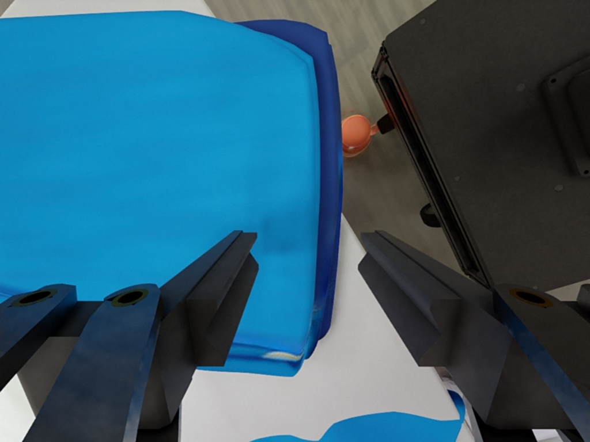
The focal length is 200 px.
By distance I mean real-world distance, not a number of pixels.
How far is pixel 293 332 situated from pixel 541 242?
20.58 inches

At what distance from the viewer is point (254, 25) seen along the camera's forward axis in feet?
0.369

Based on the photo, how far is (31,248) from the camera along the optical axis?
0.137m

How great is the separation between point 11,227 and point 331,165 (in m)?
0.215

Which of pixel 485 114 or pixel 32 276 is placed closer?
pixel 32 276

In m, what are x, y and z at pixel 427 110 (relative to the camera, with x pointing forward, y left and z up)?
(0.363, -0.239, 0.199)

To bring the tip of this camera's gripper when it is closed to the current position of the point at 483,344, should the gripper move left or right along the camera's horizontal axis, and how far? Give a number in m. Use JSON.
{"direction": "right", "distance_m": 0.034}

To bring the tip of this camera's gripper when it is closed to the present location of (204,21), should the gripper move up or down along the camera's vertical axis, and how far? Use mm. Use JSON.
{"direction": "up", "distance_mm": 114}

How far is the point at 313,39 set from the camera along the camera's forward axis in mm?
110

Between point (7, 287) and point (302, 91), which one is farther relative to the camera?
point (7, 287)

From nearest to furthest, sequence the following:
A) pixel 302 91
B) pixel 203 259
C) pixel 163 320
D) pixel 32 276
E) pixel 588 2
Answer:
pixel 163 320 → pixel 203 259 → pixel 302 91 → pixel 32 276 → pixel 588 2

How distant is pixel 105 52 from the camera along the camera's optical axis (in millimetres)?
106

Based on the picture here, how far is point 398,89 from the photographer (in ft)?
1.282

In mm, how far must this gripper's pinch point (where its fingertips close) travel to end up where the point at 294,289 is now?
34

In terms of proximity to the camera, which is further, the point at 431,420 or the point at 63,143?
the point at 431,420

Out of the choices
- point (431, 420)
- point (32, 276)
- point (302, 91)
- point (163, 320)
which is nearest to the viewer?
point (163, 320)

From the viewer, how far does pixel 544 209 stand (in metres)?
0.365

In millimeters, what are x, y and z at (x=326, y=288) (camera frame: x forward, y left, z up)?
(149, -24, -49)

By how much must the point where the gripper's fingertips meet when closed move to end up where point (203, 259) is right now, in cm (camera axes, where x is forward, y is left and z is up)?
(-4.0, 3.9, 0.2)

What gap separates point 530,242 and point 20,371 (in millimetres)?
604

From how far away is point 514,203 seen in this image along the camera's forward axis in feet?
1.217

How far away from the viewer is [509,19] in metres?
0.316

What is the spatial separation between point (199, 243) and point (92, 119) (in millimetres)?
91

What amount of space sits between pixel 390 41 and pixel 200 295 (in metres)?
0.484

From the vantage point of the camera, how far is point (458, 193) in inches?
15.11

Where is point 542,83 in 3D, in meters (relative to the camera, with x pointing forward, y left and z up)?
(0.324, -0.397, 0.221)

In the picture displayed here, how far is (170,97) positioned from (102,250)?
10.7 cm
